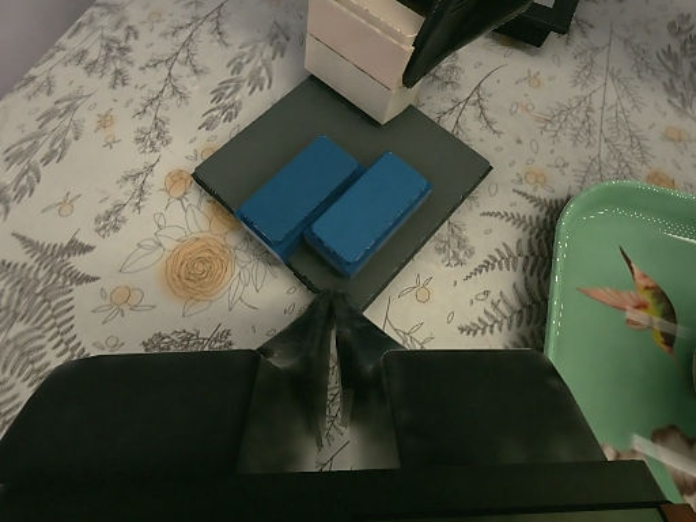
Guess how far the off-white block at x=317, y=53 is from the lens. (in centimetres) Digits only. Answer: 17
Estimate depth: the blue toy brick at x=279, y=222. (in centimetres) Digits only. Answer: 14
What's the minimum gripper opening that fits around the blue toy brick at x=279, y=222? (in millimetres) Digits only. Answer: 29
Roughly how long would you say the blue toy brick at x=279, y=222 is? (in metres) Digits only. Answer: 0.06
